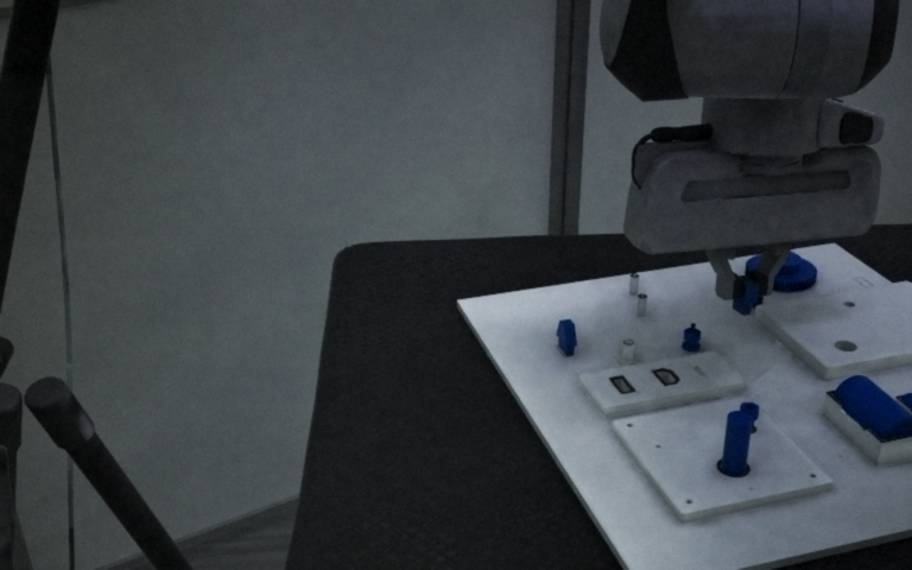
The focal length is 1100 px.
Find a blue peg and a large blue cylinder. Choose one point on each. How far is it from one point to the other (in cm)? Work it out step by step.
Blue peg: at (735, 448), depth ≈ 71.6 cm
Large blue cylinder: at (878, 412), depth ≈ 75.1 cm
Difference across the image ≈ 10.8 cm
Depth difference = 75.1 - 71.6 = 3.5 cm
Distance = sqrt(difference across the image^2 + depth difference^2) = sqrt(10.8^2 + 3.5^2) = 11.4 cm
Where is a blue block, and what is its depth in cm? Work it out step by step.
Location: (563, 328)
Edges: (565, 319), (569, 355)
Span in pixels = sqrt((569 - 565)^2 + (355 - 319)^2) = 36 px
True span ≈ 2.9 cm
Distance = focal length * true span / span in pixels = 1100 * 2.9 / 36 = 88.6 cm
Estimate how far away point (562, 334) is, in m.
0.878
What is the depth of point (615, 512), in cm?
70.6
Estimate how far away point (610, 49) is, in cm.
69.3
